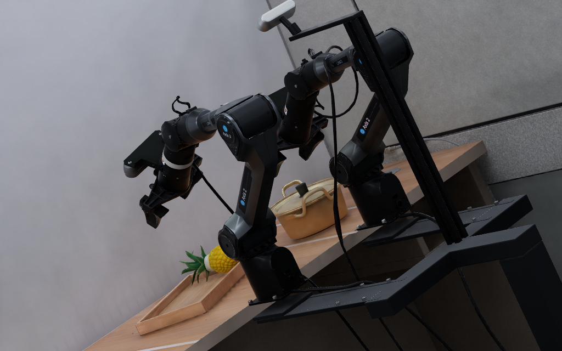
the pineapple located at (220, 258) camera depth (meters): 4.1
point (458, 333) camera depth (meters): 4.6
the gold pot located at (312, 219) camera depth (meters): 4.2
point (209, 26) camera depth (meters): 4.4
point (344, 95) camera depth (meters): 4.5
